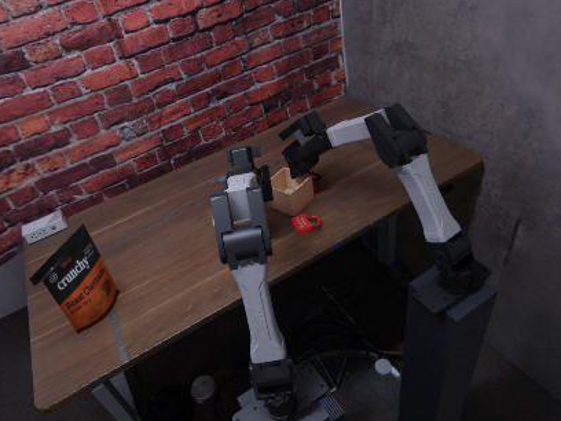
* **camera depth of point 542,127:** 3.8 feet
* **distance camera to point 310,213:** 4.2 feet
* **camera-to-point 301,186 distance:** 4.1 feet
